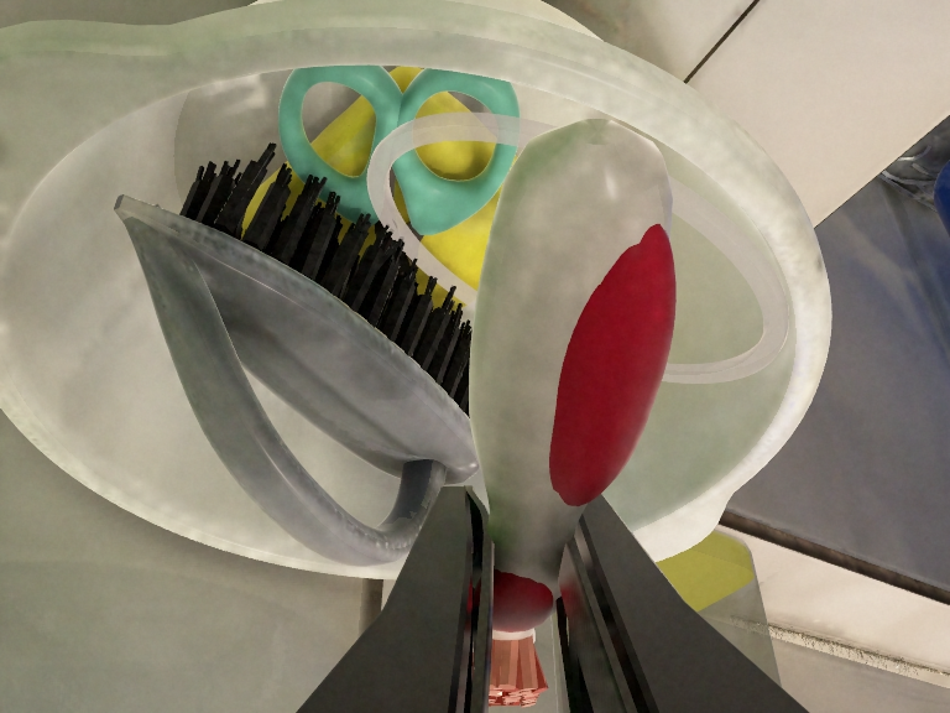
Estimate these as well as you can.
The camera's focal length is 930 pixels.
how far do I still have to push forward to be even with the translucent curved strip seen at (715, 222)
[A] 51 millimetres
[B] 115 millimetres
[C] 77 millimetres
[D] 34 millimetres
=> [C]
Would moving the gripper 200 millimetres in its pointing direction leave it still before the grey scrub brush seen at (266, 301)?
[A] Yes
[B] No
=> [B]
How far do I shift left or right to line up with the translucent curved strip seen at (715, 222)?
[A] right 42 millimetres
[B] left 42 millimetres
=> [A]
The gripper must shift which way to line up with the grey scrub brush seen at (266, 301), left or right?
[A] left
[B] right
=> [A]
